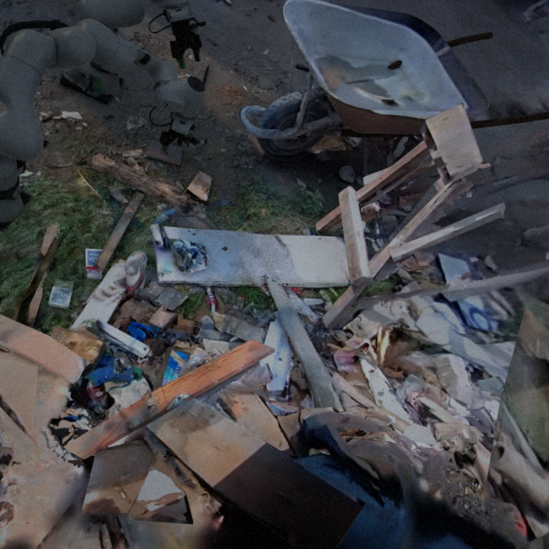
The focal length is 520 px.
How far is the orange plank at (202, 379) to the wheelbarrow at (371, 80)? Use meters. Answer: 1.63
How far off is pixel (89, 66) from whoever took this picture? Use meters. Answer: 2.08
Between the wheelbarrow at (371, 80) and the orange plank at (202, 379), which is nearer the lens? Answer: orange plank
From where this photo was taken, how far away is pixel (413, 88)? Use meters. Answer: 2.36
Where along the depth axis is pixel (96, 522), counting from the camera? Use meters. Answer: 1.06
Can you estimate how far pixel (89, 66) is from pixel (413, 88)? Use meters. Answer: 1.41
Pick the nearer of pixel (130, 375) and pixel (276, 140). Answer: pixel (130, 375)
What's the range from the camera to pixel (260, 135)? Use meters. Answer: 2.09
